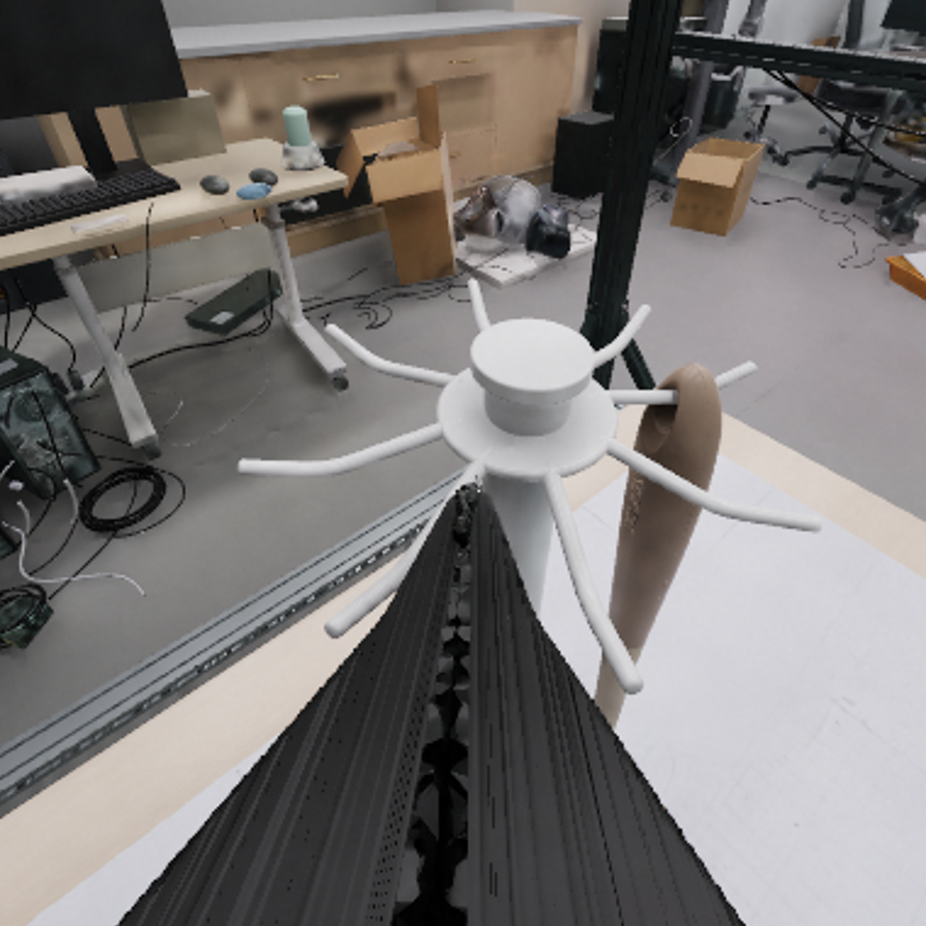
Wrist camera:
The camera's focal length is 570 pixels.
- How far forward along the gripper's pointing direction does the white utensil stand near (525, 388) sit relative to the gripper's fingertips?
- 1.7 cm
- The point at (405, 442) right of the gripper?
A) Yes
B) No
- B
- fingertips—the point at (542, 449) distance?
- 2.1 cm
- Determine the left-right offset of the white utensil stand near (525, 388) from the fingertips.
- right by 1.0 cm
- What forward distance along the gripper's axis separates the fingertips from the point at (576, 459)?
- 1.4 cm
- Which way is the point at (576, 459) from the fingertips, left or right, and how far?
A) right by 2.0 cm
B) left by 2.0 cm
- A
